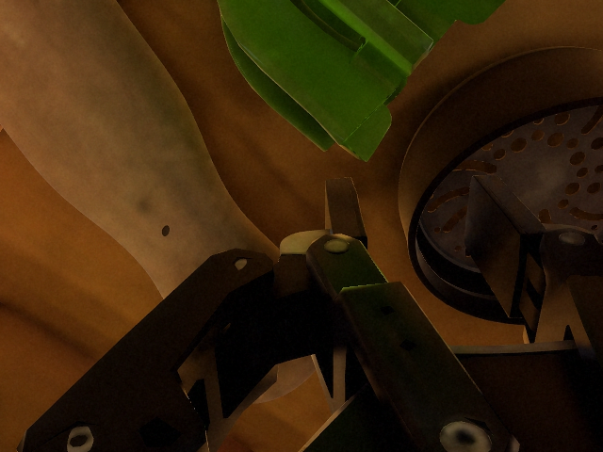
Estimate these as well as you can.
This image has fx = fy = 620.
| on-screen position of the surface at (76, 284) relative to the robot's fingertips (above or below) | Below. |
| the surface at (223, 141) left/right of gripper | Left. |
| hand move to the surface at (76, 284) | Left by 4.0 in; down by 1.3 in; forward by 0.7 in. |
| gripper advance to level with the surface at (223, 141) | 0.5 in. |
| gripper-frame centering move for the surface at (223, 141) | Left by 2.0 in; up by 0.6 in. |
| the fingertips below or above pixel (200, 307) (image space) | Above. |
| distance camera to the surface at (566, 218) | 7.7 in. |
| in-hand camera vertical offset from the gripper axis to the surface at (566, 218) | Down by 0.5 in. |
